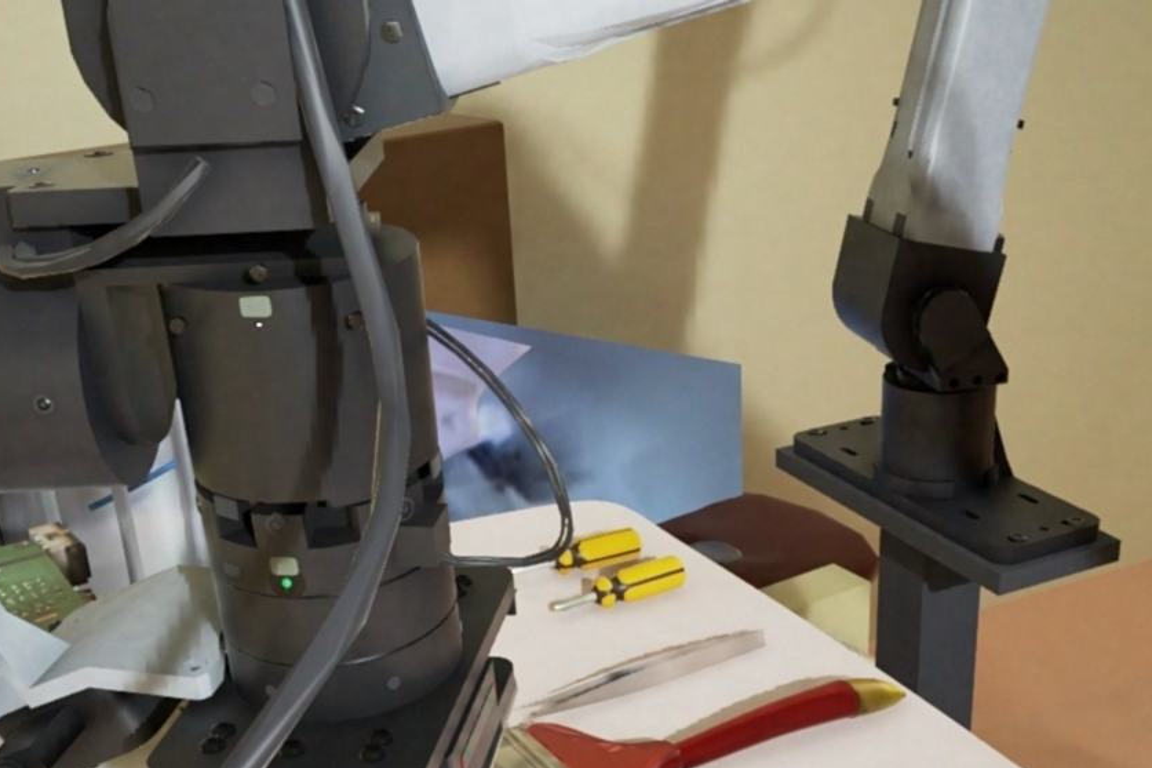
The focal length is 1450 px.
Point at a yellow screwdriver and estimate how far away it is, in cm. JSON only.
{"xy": [645, 586], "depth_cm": 72.7}
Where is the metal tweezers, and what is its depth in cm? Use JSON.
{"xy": [700, 661], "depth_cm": 66.4}
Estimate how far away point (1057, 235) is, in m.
1.855
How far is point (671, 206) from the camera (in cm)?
159.2
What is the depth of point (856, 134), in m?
1.667
